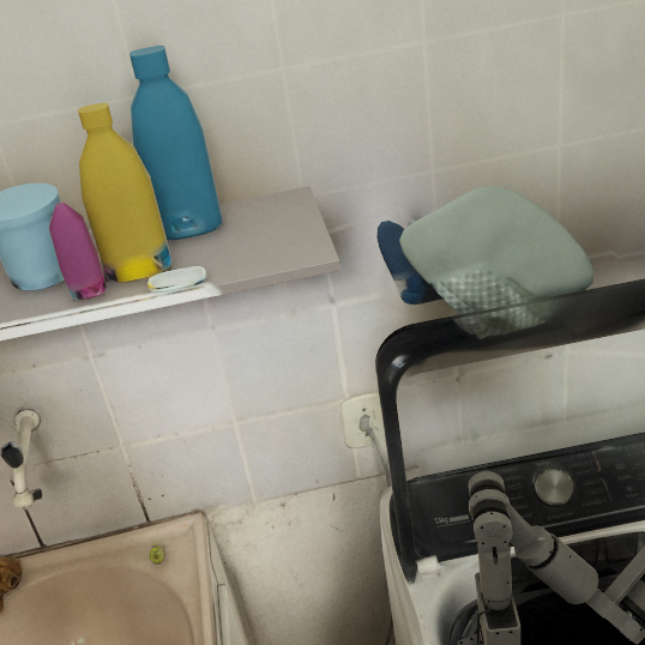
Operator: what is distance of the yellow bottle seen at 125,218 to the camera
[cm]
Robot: 110.1
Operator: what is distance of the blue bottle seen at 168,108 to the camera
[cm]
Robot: 113.8
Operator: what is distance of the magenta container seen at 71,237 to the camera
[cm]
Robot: 108.0
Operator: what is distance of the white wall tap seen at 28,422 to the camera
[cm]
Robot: 146.6
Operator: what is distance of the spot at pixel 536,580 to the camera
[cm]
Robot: 139.7
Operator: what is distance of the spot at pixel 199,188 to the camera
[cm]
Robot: 120.4
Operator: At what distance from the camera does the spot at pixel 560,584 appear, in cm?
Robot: 112.0
